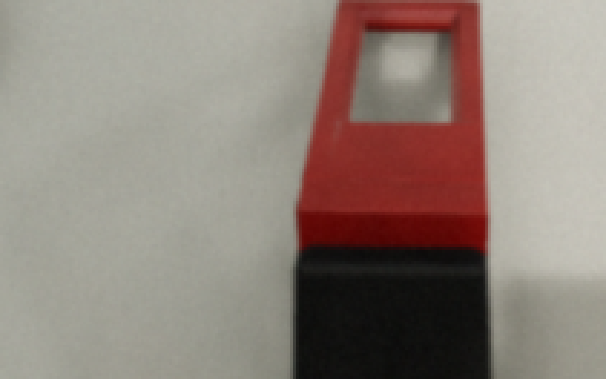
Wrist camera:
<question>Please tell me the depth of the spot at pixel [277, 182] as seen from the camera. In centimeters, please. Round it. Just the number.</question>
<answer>14</answer>
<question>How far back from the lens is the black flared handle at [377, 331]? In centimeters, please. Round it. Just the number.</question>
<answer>10</answer>
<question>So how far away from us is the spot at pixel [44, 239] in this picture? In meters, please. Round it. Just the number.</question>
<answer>0.14</answer>
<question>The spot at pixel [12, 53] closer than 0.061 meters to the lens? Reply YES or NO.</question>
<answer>NO</answer>
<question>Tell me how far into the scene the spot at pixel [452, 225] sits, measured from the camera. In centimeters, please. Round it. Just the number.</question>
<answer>10</answer>
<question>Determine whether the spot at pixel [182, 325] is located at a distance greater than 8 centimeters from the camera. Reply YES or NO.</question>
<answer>YES</answer>
